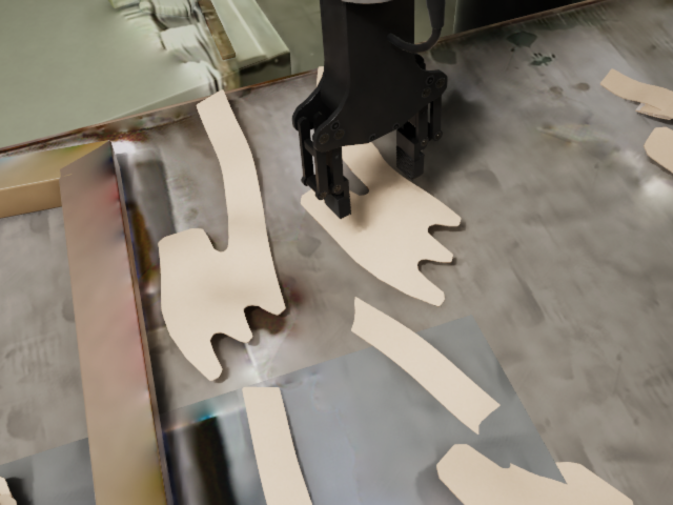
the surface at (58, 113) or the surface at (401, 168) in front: surface at (401, 168)
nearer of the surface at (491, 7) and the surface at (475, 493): surface at (475, 493)
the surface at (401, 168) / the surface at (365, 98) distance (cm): 9
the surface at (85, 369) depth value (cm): 47
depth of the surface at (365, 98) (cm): 46
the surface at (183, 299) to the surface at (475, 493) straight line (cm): 21
